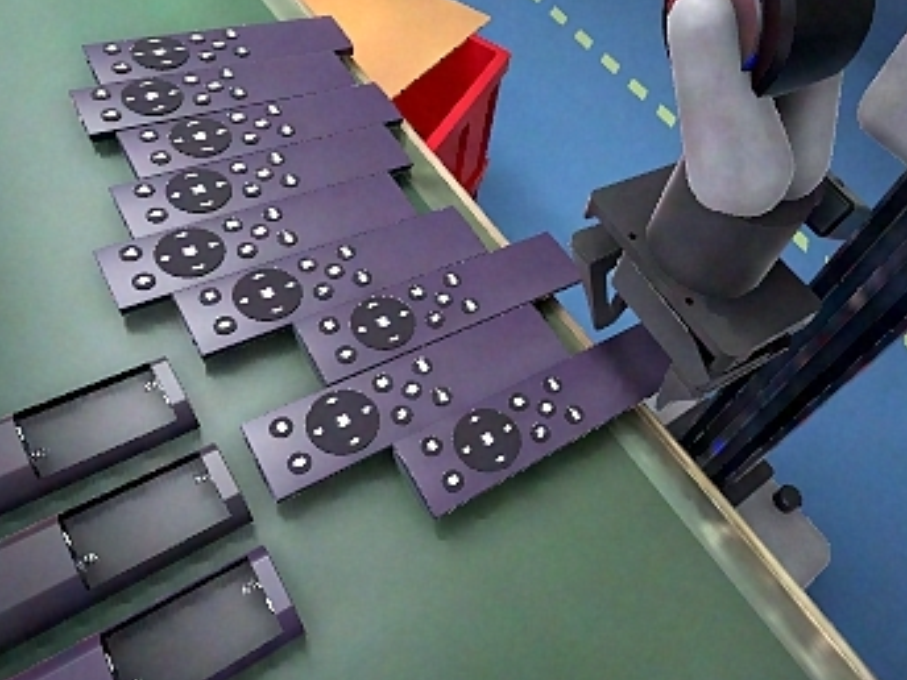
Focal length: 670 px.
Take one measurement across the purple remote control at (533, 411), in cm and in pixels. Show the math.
Physical size ≈ 4.2 cm
Opposite edges: (519, 382), (553, 450)
Size in the image = √((553 − 519)² + (450 − 382)²) = 76 px
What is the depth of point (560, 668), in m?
0.295
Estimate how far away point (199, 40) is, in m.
0.457
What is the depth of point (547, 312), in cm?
41.0
